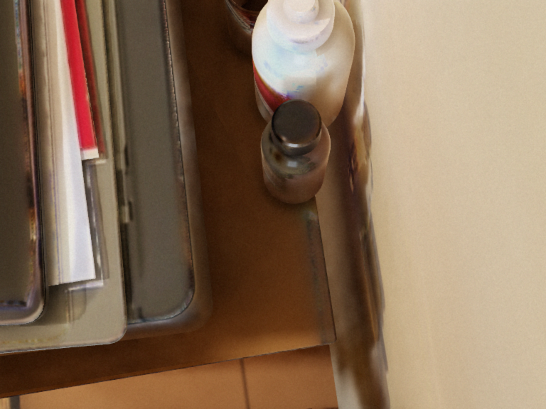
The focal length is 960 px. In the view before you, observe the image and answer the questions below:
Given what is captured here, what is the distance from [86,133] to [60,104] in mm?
24

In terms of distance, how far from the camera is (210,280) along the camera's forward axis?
0.721 metres

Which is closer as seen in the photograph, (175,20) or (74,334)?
(74,334)

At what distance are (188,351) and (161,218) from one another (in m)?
0.173

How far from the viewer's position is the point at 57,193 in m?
0.561

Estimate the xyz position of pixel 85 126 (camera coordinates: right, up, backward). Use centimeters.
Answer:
(-11.1, 4.6, -56.9)

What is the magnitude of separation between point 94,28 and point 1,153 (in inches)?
3.90

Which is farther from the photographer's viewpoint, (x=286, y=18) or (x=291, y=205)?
(x=291, y=205)

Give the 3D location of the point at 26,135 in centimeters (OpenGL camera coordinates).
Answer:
(-14.2, 4.0, -55.2)

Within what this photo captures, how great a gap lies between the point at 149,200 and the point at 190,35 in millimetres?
225

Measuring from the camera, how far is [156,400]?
1450 mm

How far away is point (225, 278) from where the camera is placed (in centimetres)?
72.1

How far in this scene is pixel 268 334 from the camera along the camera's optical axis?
0.714m

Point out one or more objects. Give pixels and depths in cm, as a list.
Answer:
- white sheets (69, 112): 57.0 cm
- bottle (284, 178): 63.9 cm

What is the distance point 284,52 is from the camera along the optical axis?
0.592m

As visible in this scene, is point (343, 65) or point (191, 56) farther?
point (191, 56)

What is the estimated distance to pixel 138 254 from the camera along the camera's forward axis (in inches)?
22.32

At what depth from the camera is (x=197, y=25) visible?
757 mm
